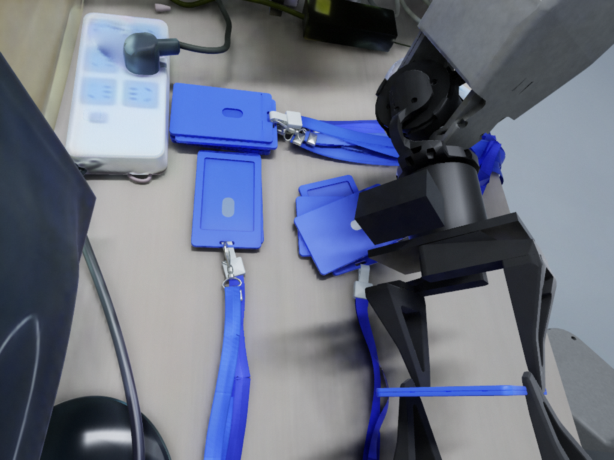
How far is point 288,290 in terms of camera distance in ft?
1.308

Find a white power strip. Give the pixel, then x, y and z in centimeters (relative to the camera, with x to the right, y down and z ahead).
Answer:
(107,93), at (-20.3, -13.9, 40.1)

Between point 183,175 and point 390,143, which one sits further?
point 390,143

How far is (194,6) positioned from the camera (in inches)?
20.32

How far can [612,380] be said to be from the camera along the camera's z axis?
80.4 cm

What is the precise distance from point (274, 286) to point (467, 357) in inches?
8.54

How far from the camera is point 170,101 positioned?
45.5 centimetres

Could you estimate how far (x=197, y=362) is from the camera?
1.159 feet

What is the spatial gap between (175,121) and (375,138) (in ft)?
0.759

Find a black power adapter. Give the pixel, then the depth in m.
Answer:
[371, 31], 0.534 m

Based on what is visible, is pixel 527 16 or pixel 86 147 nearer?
pixel 527 16

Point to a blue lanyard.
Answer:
(375, 433)

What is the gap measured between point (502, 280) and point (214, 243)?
331mm

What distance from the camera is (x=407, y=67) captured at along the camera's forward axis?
32.3 centimetres

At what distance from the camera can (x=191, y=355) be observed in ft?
1.163

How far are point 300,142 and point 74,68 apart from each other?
26.7 cm

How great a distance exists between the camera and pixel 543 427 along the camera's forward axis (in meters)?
0.195

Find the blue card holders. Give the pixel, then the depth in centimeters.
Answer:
(225, 194), 41.6 centimeters

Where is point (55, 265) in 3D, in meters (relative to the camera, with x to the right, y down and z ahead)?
(-0.136, 0.019, 0.214)

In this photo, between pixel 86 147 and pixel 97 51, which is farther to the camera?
pixel 97 51

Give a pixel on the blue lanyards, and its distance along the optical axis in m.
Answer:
(241, 412), 0.342 m

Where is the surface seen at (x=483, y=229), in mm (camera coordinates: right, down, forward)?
(111, -1, 248)
